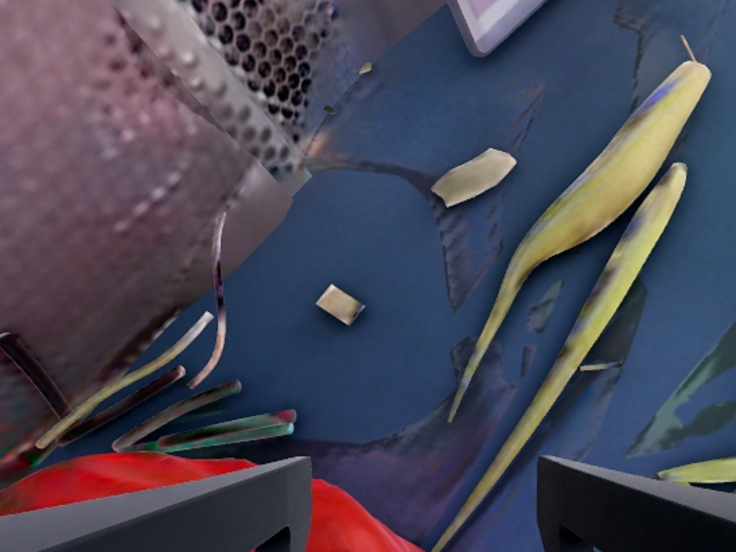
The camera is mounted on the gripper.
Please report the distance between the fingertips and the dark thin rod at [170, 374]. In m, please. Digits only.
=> 0.209
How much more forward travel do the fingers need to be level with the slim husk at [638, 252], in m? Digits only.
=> 0.112
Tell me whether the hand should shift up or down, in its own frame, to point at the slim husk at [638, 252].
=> up
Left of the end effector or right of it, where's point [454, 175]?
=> right
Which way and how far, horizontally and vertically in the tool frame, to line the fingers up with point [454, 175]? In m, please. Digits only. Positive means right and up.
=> (0.018, 0.089)
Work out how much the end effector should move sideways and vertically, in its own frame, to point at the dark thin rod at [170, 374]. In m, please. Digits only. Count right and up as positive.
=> (-0.142, -0.023)
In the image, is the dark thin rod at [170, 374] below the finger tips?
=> no
